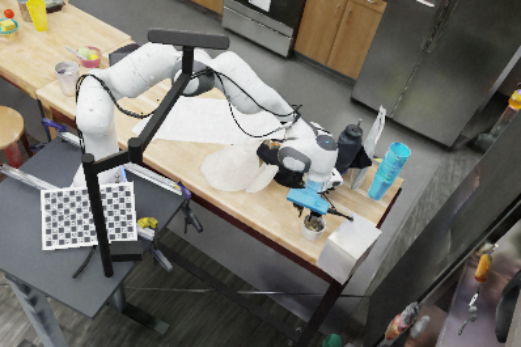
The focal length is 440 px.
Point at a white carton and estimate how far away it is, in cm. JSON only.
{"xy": [338, 253], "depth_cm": 141.3}
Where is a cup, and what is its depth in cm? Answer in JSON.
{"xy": [70, 83], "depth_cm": 184.3}
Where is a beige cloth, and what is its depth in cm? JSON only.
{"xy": [229, 170], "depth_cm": 167.4}
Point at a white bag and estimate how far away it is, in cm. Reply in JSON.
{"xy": [373, 139], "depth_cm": 161.0}
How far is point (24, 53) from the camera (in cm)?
206.1
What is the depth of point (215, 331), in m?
2.397
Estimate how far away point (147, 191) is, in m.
1.620
